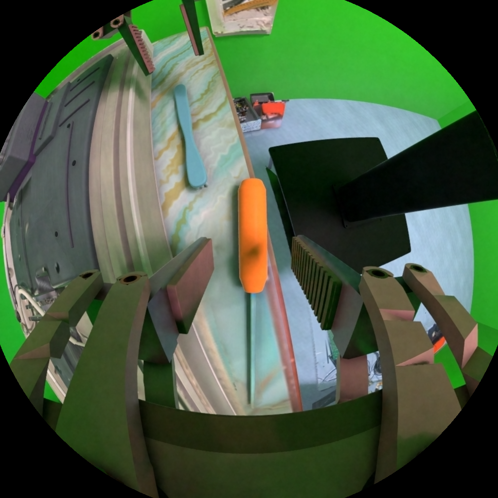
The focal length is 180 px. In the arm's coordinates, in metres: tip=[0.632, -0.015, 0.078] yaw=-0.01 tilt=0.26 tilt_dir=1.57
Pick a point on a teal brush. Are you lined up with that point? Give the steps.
Teal brush: pixel (196, 169)
Going straight down, the gripper lands at: (251, 249)
Offset right in the image ≈ -0.045 m
Offset up in the image ≈ 0.068 m
Image right, in the arm's axes = (cos(yaw), sin(yaw)) = (cos(-0.01), sin(-0.01)) = (1.000, -0.010)
Image up, in the arm's axes = (-sin(yaw), cos(yaw)) = (0.010, 1.000)
Move = offset right × image right + offset up × image up = -0.045 × (1.000, -0.010) + 0.068 × (0.010, 1.000) = (-0.044, 0.068) m
New position = tip + move = (0.632, -0.015) + (-0.044, 0.068) = (0.588, 0.053) m
Distance to move = √((-0.044)² + 0.068²) = 0.081 m
Lined up (within 0.02 m)? 0.081 ≥ 0.02, so no
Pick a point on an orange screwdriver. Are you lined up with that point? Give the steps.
Orange screwdriver: pixel (247, 244)
Going straight down, the gripper lands at: (251, 249)
Offset right in the image ≈ -0.003 m
Offset up in the image ≈ 0.005 m
Image right, in the arm's axes = (cos(yaw), sin(yaw)) = (cos(-0.01), sin(-0.01)) = (1.000, -0.010)
Image up, in the arm's axes = (-sin(yaw), cos(yaw)) = (0.010, 1.000)
Move = offset right × image right + offset up × image up = -0.003 × (1.000, -0.010) + 0.005 × (0.010, 1.000) = (-0.003, 0.005) m
New position = tip + move = (0.632, -0.015) + (-0.003, 0.005) = (0.629, -0.010) m
Distance to move = √((-0.003)² + 0.005²) = 0.006 m
Lined up (within 0.02 m)? 0.006 < 0.02, so yes
